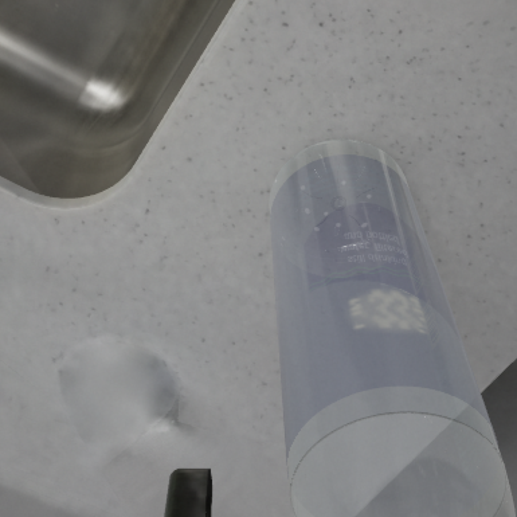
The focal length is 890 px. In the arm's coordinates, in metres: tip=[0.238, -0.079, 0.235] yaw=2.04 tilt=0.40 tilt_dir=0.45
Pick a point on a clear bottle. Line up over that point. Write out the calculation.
Clear bottle: at (420, 474)
Going straight down, the gripper lands at: (293, 1)
Gap right in the picture ≈ 0.029 m
Gap up in the picture ≈ -0.069 m
Picture right, in the arm's axes = (cos(yaw), sin(yaw)) = (cos(2.04), sin(2.04)) = (-0.452, 0.892)
Picture up, in the arm's axes = (-sin(yaw), cos(yaw)) = (-0.892, -0.452)
Move = gap right × picture right + gap up × picture up = 0.029 × (-0.452, 0.892) + (-0.069) × (-0.892, -0.452) = (0.048, 0.057) m
Goal = tip + move = (0.238, -0.079) + (0.048, 0.057) = (0.286, -0.022) m
Distance to move = √(0.048² + 0.057²) = 0.075 m
Lined up to begin with (within 0.02 m)? 0.075 ≥ 0.02, so no
